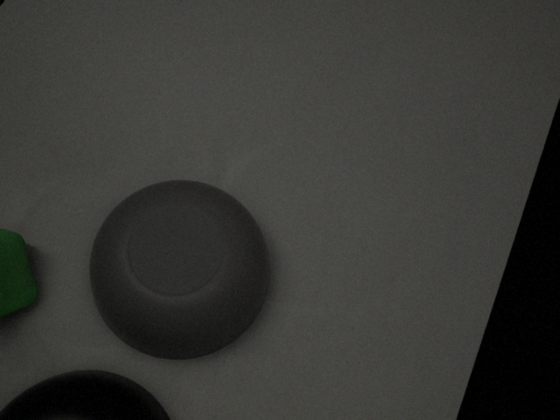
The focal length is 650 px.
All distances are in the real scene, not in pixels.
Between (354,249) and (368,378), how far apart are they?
123 millimetres

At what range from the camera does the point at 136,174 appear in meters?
0.644

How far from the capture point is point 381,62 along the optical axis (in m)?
0.709

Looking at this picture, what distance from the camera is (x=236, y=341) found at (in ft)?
1.951

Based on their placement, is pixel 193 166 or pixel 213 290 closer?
pixel 213 290

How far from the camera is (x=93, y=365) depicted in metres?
0.578

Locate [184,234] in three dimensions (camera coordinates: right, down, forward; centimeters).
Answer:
(-8.2, 2.1, 55.6)

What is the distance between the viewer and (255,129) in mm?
670

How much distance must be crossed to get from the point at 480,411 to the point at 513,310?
229 millimetres

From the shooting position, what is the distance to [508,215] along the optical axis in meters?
0.657

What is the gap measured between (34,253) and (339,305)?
0.292 m

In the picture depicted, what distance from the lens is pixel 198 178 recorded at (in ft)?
2.123

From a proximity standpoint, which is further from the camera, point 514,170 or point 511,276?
point 511,276

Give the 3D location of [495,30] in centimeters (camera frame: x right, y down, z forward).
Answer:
(24.5, -20.4, 73.5)

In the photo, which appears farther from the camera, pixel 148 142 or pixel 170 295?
pixel 148 142

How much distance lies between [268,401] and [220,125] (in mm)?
278

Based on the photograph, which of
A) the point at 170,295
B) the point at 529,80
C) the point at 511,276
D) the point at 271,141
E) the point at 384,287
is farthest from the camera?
the point at 511,276

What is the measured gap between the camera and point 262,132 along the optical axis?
0.670m

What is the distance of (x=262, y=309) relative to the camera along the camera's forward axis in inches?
23.88

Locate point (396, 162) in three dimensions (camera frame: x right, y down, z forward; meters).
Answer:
(0.121, -0.049, 0.669)

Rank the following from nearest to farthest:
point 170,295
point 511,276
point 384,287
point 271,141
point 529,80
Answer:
point 170,295, point 384,287, point 271,141, point 529,80, point 511,276

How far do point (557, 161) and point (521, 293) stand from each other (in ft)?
1.131

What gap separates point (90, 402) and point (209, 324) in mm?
111
